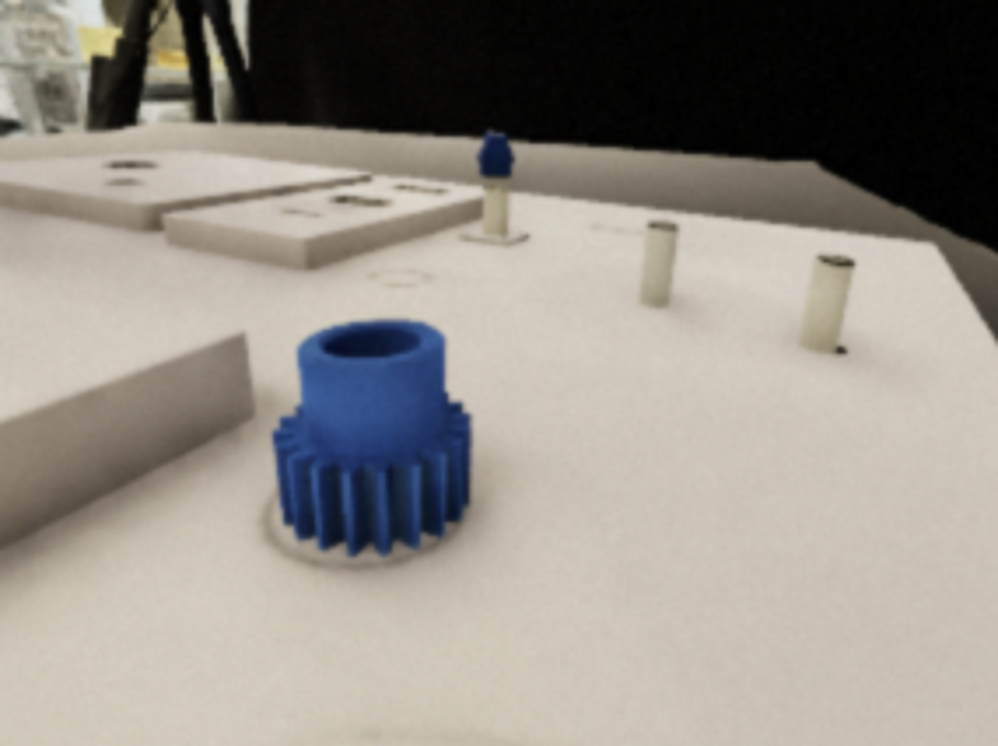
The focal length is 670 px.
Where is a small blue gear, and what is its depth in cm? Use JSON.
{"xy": [344, 439], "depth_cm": 6.9}
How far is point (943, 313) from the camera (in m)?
0.170
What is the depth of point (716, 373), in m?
0.124
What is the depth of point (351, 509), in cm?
6.8
